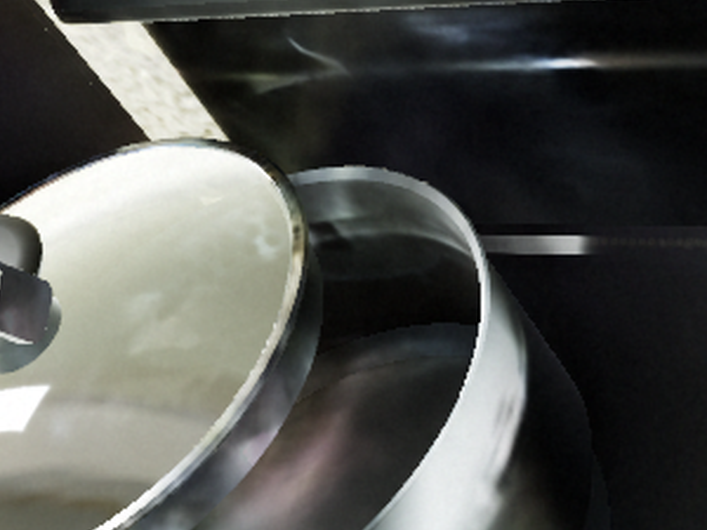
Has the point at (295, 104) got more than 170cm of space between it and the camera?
no

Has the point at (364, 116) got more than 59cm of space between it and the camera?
yes

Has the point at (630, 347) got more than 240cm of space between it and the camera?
no

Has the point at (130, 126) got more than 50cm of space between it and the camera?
yes

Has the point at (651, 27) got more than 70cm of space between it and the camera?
yes

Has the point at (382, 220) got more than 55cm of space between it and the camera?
yes

